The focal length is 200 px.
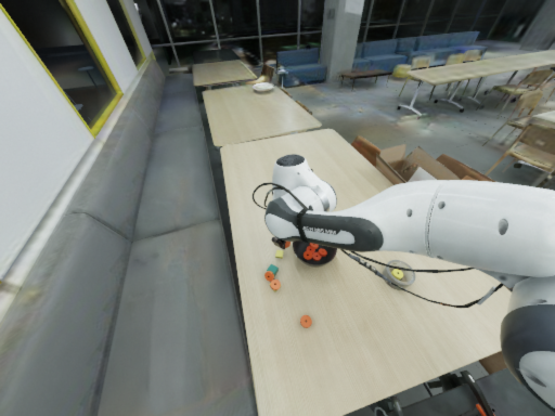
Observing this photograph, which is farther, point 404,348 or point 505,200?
point 404,348

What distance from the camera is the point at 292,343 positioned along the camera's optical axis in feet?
2.03

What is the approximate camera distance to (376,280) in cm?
74.8

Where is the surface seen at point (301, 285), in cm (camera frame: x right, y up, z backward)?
(9.0, -28.6, -74.4)

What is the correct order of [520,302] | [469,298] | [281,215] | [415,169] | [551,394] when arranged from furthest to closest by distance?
1. [415,169]
2. [469,298]
3. [281,215]
4. [520,302]
5. [551,394]

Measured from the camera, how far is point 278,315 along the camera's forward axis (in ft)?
2.22

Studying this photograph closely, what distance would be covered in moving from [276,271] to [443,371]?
1.814ft

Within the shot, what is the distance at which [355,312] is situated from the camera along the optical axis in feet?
2.21

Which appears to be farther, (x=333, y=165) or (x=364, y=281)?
(x=333, y=165)

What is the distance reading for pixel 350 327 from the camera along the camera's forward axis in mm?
643

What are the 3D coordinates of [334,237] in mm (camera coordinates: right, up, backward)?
(93, -49, -330)

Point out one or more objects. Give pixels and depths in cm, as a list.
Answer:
- black bowl (298, 247): 84.4 cm
- cardboard box (398, 171): 134.1 cm

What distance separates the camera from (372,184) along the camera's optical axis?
3.703 ft

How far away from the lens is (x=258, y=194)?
110.7 cm

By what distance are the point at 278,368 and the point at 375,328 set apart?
325 millimetres

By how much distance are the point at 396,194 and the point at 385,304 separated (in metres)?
0.57

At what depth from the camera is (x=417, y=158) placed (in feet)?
3.92

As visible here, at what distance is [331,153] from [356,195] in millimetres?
436
